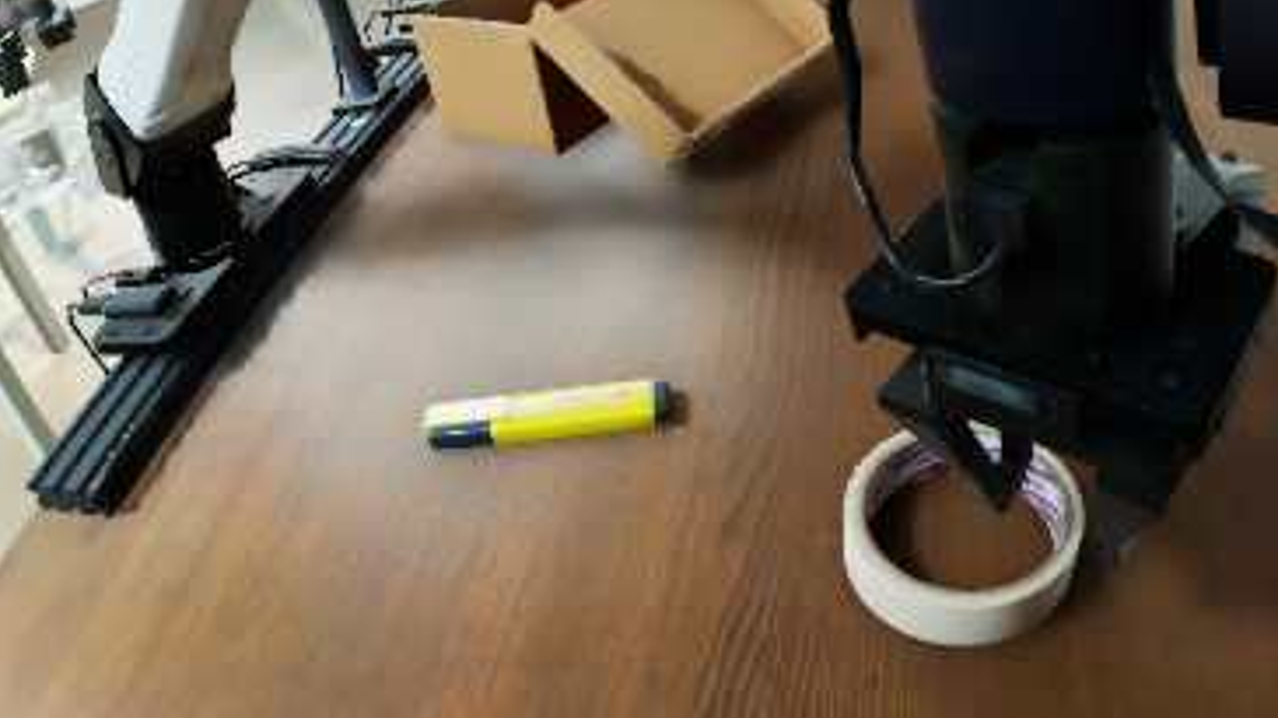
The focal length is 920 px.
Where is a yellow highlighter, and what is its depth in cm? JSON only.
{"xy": [572, 418], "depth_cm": 41.2}
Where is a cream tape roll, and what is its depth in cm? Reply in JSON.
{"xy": [1013, 607], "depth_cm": 28.5}
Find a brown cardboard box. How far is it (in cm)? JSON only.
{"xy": [747, 29], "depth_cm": 65.2}
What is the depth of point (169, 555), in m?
0.408
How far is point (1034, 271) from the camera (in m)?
0.182
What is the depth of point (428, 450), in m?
0.432
